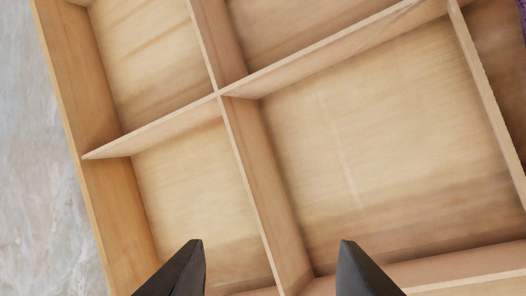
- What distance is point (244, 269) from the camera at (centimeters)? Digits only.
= 24.3
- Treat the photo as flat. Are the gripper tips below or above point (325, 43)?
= below
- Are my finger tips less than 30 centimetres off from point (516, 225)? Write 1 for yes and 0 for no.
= 1
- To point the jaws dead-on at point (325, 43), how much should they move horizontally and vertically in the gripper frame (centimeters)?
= right 2.3 / up 2.8
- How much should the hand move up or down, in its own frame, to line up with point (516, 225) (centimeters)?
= down 4.4
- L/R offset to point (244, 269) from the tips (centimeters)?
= left 1.5
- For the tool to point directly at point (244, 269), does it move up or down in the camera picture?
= down
